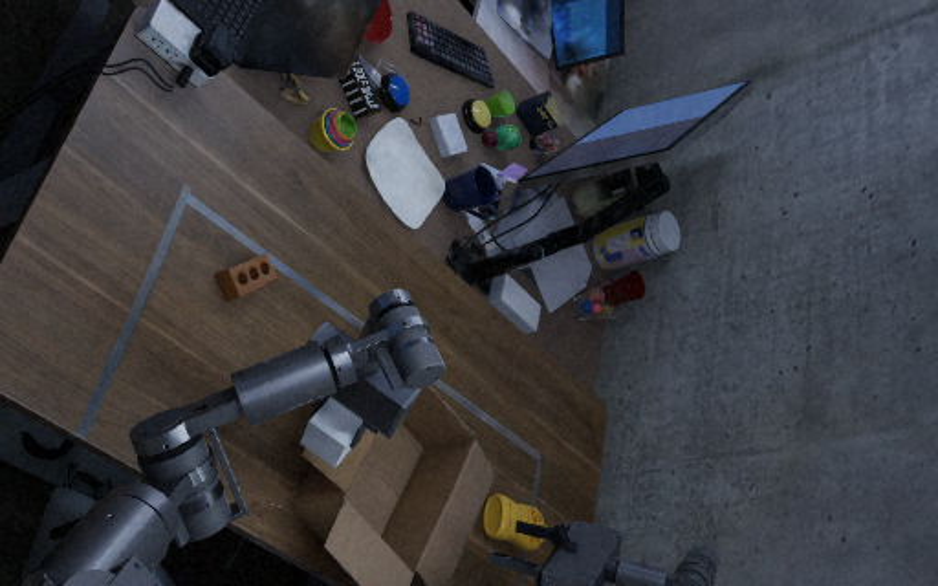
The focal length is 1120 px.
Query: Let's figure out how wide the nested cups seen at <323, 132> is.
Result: Probably around 9 centimetres.
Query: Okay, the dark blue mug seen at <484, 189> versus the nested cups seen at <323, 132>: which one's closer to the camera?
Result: Should be the nested cups.
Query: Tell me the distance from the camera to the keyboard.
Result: I'd estimate 259 centimetres.
